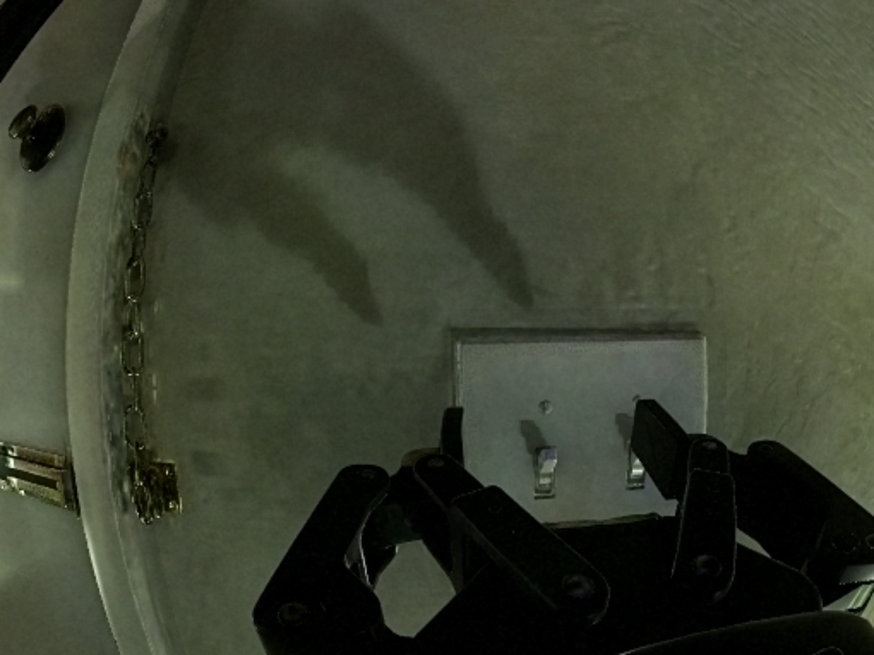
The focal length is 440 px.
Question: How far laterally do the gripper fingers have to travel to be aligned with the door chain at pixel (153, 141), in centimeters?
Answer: 20.4 left

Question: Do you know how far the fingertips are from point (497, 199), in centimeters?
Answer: 10.5

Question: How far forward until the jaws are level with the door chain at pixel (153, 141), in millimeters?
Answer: 53

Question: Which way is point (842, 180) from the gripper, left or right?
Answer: right

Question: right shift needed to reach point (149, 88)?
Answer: no

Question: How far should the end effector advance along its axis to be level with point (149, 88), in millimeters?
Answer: 72

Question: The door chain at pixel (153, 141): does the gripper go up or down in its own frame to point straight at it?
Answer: up

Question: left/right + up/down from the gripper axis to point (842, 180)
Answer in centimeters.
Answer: 22.4 right; 12.4 up

